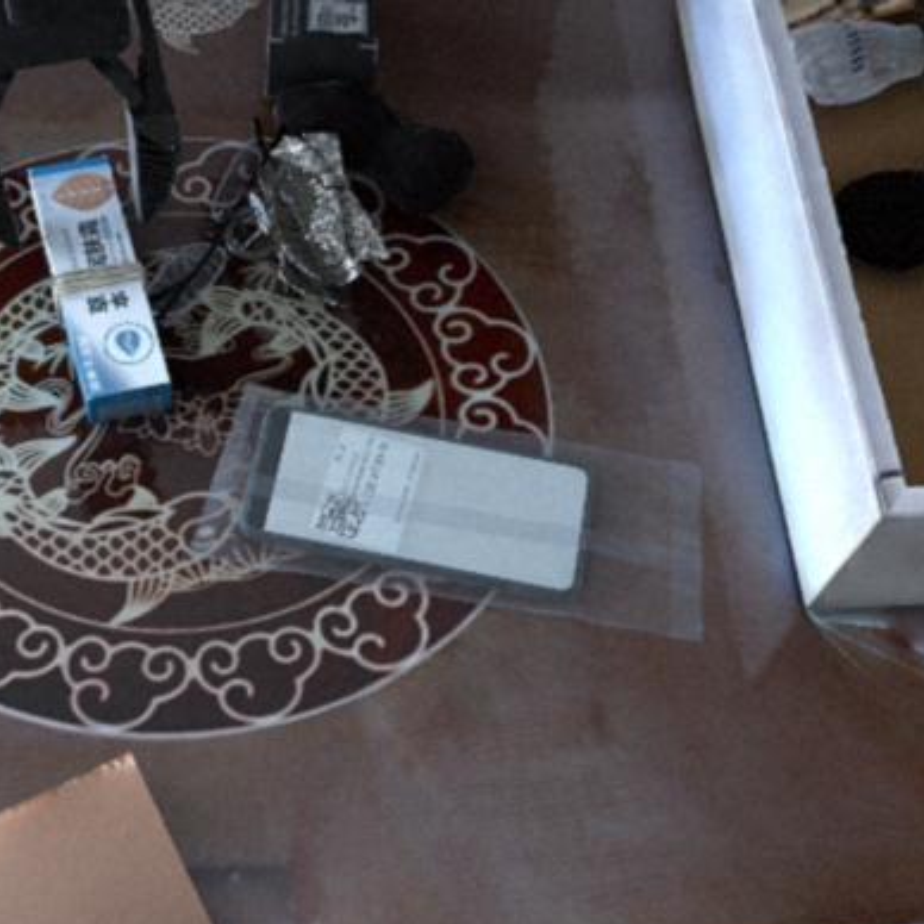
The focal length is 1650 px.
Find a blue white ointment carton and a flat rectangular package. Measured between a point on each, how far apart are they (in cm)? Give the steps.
Blue white ointment carton: pixel (72, 194), depth ≈ 86.7 cm
Flat rectangular package: pixel (625, 565), depth ≈ 81.3 cm
Gap in the image plane ≈ 34.2 cm
Depth gap = 86.7 - 81.3 = 5.4 cm
Distance = √(gap in the image plane² + depth gap²) = √(34.2² + 5.4²) = 34.6 cm
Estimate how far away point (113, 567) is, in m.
0.800
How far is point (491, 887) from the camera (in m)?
0.743
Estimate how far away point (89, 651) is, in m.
0.780
